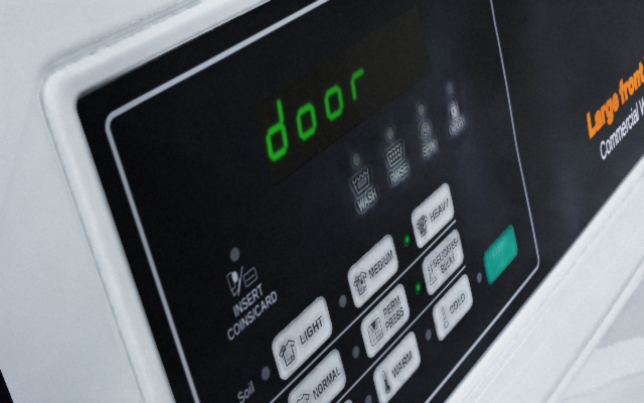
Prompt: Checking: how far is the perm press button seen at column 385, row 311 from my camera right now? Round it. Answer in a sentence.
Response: Measured from the camera, the perm press button seen at column 385, row 311 is 0.29m away.

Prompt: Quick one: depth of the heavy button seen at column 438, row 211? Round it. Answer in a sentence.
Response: The image puts the heavy button seen at column 438, row 211 at a depth of 0.31m.

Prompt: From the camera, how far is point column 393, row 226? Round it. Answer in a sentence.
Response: The camera sees point column 393, row 226 at a depth of 0.29m.

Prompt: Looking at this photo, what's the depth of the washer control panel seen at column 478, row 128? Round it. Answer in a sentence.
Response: The image puts the washer control panel seen at column 478, row 128 at a depth of 0.33m.

